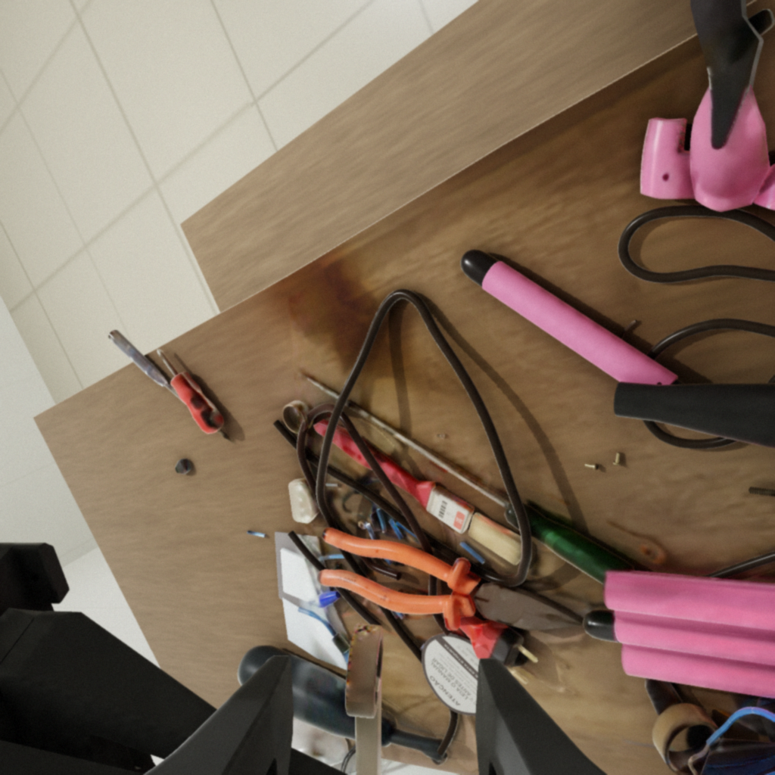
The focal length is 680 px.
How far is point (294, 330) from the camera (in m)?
0.53
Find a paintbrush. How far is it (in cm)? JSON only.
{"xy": [431, 496], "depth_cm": 49.2}
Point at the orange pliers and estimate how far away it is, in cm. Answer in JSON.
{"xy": [460, 606], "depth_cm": 48.9}
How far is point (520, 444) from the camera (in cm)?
44.0
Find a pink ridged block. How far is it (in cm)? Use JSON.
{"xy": [723, 619], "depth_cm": 37.1}
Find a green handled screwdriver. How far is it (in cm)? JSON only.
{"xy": [570, 542], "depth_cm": 42.4}
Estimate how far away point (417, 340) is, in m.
0.46
